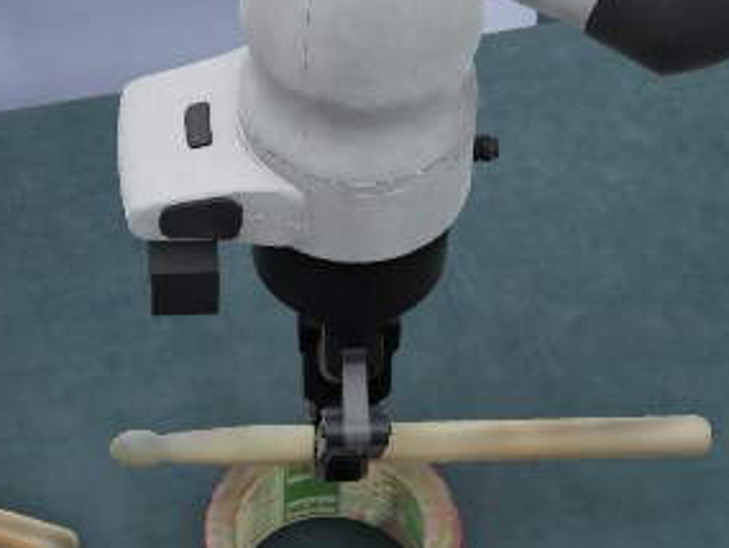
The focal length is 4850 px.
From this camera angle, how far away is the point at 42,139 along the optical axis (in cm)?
214.3

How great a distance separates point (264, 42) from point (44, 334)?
0.383m

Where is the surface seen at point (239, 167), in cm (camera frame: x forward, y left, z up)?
(177.4, 4.6, 3.9)

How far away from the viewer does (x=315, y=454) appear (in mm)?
1931

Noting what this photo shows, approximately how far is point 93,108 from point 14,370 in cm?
15.1

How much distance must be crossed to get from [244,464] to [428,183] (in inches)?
8.63

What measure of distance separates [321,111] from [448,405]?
34.9cm

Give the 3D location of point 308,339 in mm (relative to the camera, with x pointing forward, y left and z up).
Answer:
(1864, 22, -25)

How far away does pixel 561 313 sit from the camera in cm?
209.0

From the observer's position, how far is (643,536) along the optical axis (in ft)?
6.616

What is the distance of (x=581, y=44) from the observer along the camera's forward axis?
86.16 inches

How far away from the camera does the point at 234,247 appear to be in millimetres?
2108

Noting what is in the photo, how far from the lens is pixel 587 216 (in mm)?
2125

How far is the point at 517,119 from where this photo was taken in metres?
2.159

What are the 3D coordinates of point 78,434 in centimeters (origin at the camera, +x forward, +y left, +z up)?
(204.1, 12.1, -6.7)

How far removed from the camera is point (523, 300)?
2.094 metres

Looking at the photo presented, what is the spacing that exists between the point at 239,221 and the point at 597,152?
1.307 feet
